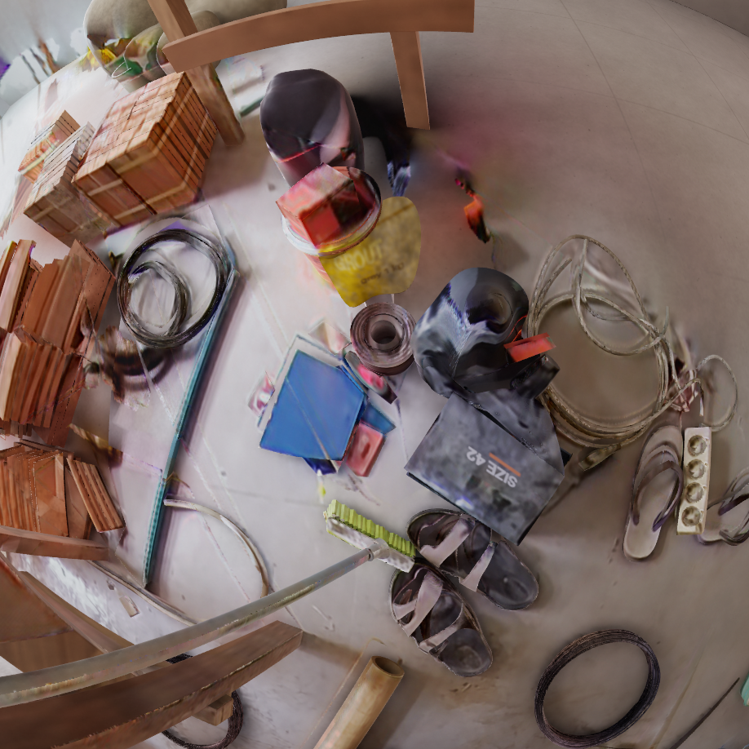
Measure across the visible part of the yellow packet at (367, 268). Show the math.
True size ≈ 17.5 cm
Opposite edges: (339, 294), (420, 222)
Size in the image = √((420 − 339)² + (294 − 222)²) = 108 px
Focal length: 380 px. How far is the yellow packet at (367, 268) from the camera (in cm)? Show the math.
Distance = focal length × true size / size in the image = 380 × 17.5 / 108 = 61.6 cm
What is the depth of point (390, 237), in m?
0.578
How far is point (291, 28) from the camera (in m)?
0.514
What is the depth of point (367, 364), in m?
0.614
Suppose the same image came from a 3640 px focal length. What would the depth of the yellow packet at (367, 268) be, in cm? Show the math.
Distance = focal length × true size / size in the image = 3640 × 17.5 / 108 = 589.8 cm
